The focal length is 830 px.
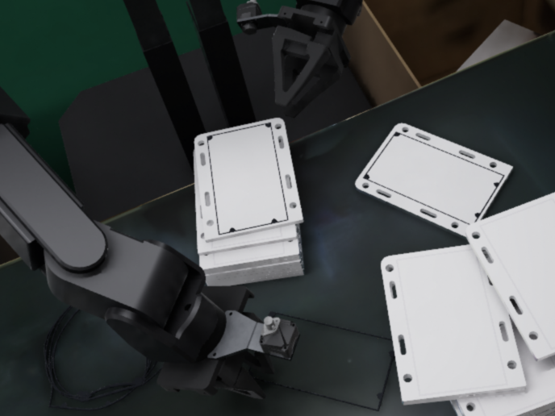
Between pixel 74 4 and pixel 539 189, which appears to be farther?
pixel 74 4

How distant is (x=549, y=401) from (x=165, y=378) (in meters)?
0.33

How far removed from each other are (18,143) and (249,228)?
26.6cm

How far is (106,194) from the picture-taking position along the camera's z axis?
5.320 ft

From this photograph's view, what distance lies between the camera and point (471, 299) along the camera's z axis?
0.75 metres

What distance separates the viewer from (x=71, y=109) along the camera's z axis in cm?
176.6

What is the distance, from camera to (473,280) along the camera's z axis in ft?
2.49

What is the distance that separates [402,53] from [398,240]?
3.510 feet

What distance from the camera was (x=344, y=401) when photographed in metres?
0.80

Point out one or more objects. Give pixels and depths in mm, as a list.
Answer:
- white flat plate (256, 202): 881 mm

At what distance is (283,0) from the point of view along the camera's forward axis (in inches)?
87.00

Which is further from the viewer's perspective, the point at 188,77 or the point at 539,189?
the point at 188,77

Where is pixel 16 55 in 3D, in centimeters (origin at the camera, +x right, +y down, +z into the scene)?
(-71.0, -41.6, 226.2)

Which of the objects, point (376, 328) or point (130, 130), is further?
point (130, 130)

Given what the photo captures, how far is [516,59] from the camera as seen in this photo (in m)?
1.00

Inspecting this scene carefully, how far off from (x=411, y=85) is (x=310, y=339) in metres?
0.65

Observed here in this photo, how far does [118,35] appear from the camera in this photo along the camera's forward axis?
224.0cm

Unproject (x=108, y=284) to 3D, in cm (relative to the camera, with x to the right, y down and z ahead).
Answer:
(-13.5, 6.1, 66.3)
